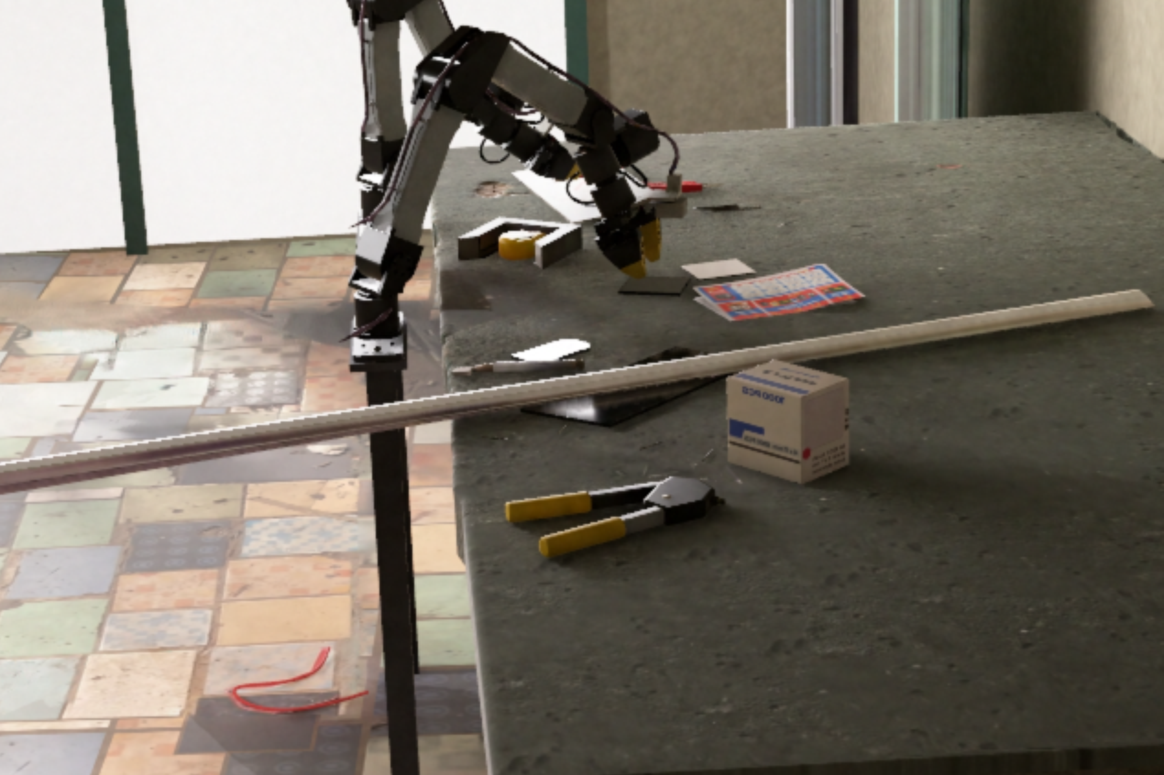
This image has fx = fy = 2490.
- the white carton box width estimate (feet): 0.5
